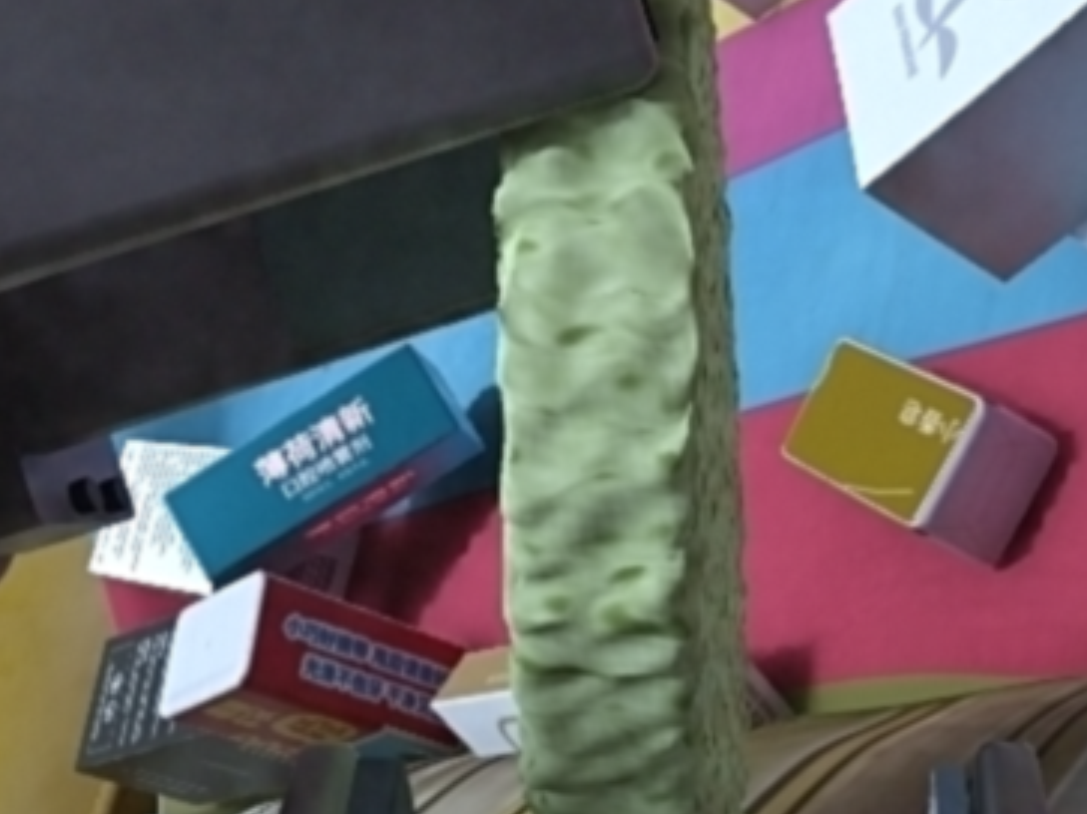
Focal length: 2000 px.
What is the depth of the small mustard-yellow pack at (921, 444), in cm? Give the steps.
Real span ≈ 2.6 cm
Edge pixels: (886, 516), (952, 383)
Apparent span = √((952 − 886)² + (516 − 383)²) = 148 px
Depth = focal length × real span ÷ apparent span = 2000 × 2.6 ÷ 148 = 35.1 cm
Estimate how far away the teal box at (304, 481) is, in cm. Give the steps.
Real span ≈ 7.2 cm
Edge pixels: (192, 552), (451, 391)
Apparent span = √((451 − 192)² + (552 − 391)²) = 305 px
Depth = focal length × real span ÷ apparent span = 2000 × 7.2 ÷ 305 = 47.2 cm
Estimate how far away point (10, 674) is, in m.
0.627
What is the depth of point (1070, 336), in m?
0.358
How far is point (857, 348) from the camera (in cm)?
36.8
